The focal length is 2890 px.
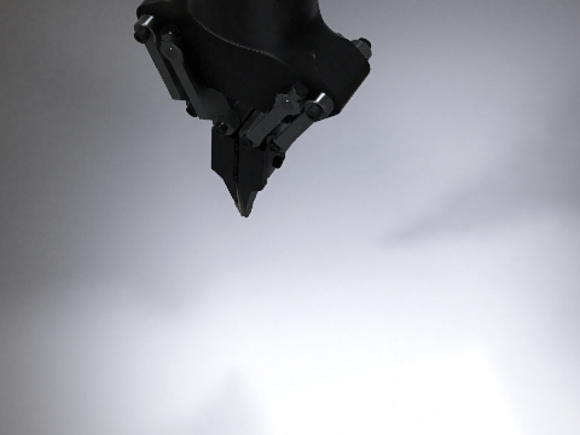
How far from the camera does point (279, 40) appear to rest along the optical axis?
1098 mm

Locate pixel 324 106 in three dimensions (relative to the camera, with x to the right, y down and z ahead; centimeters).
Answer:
(1.3, -4.2, 110.8)

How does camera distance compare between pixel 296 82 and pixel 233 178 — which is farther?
pixel 233 178

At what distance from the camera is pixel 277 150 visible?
115.0 cm

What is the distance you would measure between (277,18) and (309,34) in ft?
0.08

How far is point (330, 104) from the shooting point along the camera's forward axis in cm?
111.1

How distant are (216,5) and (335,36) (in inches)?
2.14

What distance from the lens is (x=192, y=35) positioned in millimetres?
1130

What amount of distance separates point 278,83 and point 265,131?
0.080ft

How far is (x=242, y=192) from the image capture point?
1197mm

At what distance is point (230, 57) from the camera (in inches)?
44.36

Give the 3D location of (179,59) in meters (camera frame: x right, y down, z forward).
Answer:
(-0.043, -0.062, 1.134)

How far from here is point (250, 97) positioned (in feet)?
3.73

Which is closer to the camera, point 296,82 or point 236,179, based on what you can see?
point 296,82

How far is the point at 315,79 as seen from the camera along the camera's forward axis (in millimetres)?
1108

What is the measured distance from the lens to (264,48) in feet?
3.61

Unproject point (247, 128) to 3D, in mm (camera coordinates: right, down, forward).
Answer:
(-17, -36, 1157)

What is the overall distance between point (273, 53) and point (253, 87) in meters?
0.03

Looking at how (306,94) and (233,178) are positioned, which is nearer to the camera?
(306,94)

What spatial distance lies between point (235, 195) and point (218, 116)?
0.06m
